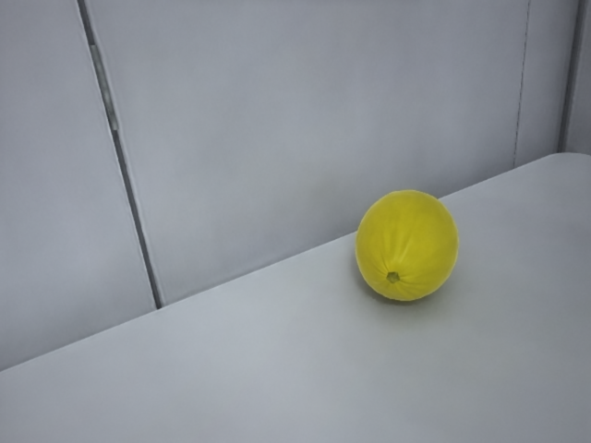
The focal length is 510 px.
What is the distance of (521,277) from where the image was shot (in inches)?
13.47

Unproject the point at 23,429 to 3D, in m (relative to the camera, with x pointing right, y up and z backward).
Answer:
(-0.137, -0.105, -0.258)

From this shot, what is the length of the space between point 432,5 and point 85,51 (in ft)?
0.887

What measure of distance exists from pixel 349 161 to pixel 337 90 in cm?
5.7

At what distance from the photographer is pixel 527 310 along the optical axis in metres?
0.310

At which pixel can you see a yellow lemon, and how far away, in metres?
[410, 226], 0.292 metres

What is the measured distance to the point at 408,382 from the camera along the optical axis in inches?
10.45

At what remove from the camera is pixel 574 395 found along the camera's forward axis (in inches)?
9.80

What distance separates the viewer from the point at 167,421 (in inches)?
10.05

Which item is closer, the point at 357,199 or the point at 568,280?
the point at 568,280

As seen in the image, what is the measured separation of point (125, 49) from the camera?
283mm

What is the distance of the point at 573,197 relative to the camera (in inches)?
17.50

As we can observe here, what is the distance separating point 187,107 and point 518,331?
0.236 metres

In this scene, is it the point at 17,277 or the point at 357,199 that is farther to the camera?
the point at 357,199

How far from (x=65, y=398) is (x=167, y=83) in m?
0.185

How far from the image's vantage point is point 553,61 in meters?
0.522

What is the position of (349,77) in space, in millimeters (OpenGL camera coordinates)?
(40, 107, -381)

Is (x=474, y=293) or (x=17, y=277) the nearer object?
(x=17, y=277)
